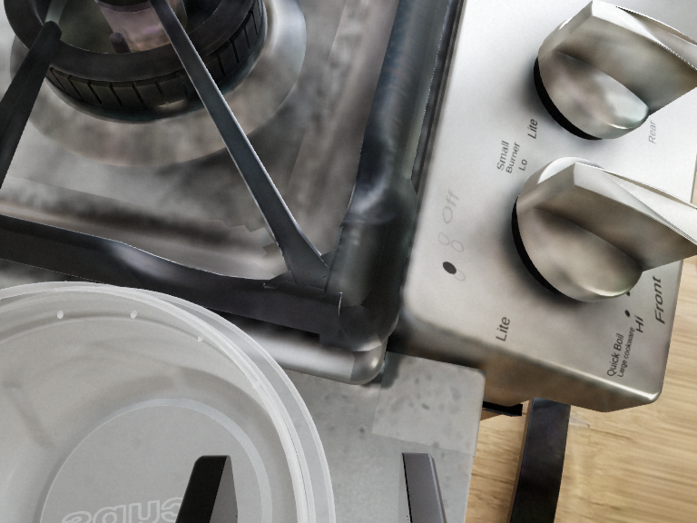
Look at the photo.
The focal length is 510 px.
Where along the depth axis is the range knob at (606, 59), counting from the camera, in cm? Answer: 19.0 cm
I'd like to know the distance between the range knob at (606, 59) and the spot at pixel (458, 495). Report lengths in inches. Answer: 6.5 in
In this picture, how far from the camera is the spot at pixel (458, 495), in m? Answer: 0.169 m
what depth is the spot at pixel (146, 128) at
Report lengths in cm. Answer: 24.7 cm
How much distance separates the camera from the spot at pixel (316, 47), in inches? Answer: 11.0 in
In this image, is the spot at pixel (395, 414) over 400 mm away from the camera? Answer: no
